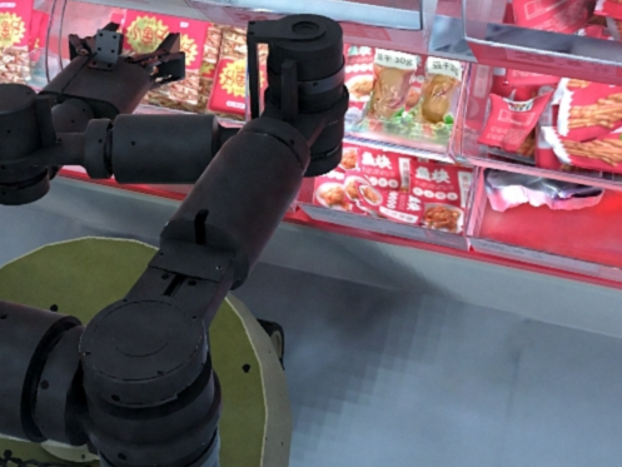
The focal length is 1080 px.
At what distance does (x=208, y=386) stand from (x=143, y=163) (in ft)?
0.980

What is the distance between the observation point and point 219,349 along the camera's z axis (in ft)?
5.183

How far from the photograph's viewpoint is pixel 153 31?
130.2cm

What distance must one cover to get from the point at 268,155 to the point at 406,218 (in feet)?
2.057

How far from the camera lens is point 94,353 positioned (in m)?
0.723

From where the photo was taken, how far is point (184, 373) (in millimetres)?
717

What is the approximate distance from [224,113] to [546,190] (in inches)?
16.47

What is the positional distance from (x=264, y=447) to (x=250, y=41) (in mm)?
768

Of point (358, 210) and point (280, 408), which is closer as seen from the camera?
point (358, 210)

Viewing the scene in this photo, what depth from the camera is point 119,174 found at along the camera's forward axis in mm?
992

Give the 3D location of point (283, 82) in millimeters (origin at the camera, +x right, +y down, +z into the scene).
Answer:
(-23, -128, 907)

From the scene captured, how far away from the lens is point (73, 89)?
114.5 centimetres

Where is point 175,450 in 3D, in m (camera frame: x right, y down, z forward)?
(-0.091, 0.146, 0.743)

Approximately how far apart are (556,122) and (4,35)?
29.19 inches

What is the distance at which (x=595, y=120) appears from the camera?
1223 mm

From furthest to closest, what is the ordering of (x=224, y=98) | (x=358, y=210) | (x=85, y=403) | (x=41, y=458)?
(x=41, y=458) > (x=358, y=210) > (x=224, y=98) > (x=85, y=403)

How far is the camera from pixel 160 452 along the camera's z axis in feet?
2.427

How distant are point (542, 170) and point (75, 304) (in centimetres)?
77.6

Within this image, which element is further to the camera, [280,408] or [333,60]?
[280,408]

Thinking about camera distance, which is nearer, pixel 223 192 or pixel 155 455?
pixel 155 455

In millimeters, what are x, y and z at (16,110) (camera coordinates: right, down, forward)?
(-262, -109, 966)

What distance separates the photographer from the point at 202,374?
753 millimetres

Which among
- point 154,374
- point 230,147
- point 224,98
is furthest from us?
point 224,98
